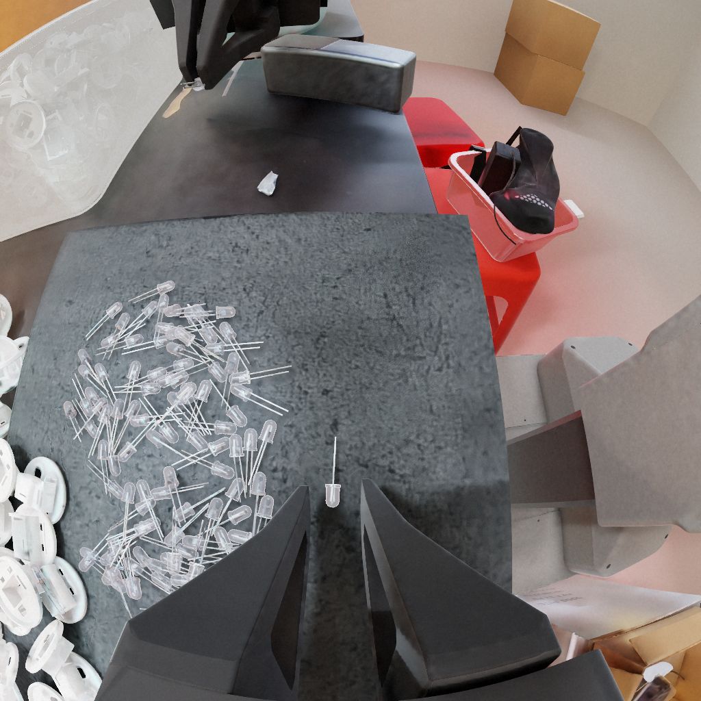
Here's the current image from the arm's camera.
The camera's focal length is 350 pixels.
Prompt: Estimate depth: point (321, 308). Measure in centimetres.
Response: 15.4 cm

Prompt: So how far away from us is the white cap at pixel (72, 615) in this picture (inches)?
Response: 3.4 in

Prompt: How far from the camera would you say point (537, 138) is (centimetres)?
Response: 48.9 cm

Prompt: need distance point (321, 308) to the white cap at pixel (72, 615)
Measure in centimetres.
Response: 18.8 cm

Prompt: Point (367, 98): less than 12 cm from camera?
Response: No

